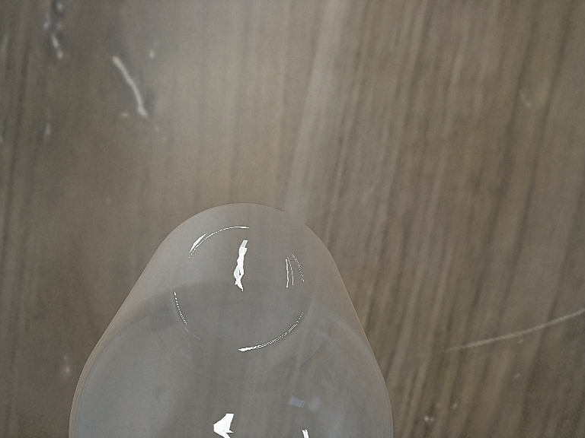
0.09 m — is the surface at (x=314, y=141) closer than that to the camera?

nope

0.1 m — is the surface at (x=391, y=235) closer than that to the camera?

nope

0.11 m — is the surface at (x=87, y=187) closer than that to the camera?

nope

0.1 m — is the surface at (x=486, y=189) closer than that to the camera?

nope

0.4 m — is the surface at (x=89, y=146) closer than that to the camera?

yep

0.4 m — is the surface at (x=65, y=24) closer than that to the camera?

yep

